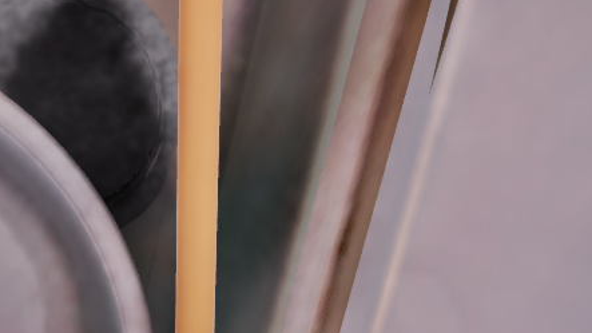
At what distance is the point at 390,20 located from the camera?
5.81 inches

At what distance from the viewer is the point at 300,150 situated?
0.585 ft

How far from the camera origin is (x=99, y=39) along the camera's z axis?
337 millimetres

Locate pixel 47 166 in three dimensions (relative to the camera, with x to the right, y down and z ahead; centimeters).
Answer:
(-10.8, 0.0, 24.9)

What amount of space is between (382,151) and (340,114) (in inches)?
0.56

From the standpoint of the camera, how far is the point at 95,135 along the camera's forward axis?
344 mm

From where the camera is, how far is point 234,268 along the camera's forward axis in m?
0.24

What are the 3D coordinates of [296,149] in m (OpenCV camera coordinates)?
(0.000, -0.005, 0.183)

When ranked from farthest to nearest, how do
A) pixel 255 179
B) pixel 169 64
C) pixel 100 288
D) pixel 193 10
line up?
pixel 169 64
pixel 100 288
pixel 255 179
pixel 193 10

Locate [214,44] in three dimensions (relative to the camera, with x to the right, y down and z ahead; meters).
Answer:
(-0.013, -0.020, 0.097)

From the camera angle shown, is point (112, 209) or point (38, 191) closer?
point (38, 191)

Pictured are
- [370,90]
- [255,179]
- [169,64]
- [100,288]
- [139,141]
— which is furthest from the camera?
[139,141]

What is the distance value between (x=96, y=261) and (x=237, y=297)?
107 millimetres

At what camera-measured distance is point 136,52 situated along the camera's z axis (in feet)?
1.12

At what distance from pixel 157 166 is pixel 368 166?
0.20m

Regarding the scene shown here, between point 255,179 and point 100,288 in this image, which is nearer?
point 255,179

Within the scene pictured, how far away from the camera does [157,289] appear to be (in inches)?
13.17

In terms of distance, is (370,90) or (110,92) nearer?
(370,90)

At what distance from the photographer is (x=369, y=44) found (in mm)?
148

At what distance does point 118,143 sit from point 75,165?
96 mm

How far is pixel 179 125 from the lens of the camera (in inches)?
3.87

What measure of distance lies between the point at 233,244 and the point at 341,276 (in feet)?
0.35

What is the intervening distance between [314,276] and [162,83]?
204mm
